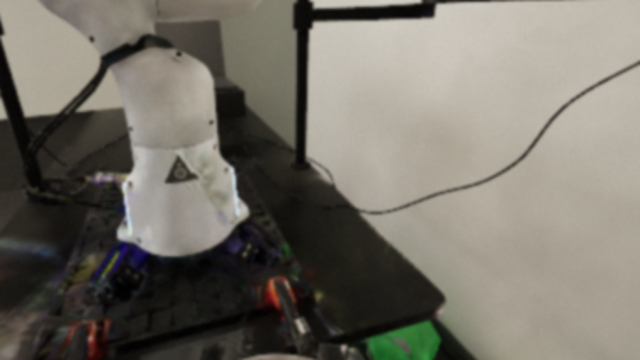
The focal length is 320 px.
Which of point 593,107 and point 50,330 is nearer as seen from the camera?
point 50,330

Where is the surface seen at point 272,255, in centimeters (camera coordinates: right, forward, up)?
(-7.5, 43.3, -9.7)

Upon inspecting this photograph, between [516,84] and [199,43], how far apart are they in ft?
3.460

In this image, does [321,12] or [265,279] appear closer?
[265,279]

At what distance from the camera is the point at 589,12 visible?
0.788 m

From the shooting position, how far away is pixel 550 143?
0.924 metres

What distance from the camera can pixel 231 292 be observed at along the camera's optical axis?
15.25 inches

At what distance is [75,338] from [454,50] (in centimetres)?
117.6

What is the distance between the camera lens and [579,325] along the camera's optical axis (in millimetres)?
981

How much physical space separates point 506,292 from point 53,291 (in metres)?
1.176

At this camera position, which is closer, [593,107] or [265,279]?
[265,279]

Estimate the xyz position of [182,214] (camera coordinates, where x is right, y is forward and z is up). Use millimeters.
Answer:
(-178, 375, -42)

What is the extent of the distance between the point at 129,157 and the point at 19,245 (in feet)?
1.150

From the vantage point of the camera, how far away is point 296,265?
44.1 cm

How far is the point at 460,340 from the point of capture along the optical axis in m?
1.354

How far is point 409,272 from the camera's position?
0.471m

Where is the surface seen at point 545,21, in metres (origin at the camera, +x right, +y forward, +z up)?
(0.514, 0.859, 0.392)

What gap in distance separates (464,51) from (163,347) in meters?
1.101

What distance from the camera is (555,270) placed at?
0.996 meters

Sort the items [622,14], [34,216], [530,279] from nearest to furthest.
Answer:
[34,216]
[622,14]
[530,279]

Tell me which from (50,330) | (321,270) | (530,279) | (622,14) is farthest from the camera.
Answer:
(530,279)

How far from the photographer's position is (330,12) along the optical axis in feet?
1.879

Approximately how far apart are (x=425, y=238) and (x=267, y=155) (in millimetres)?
850
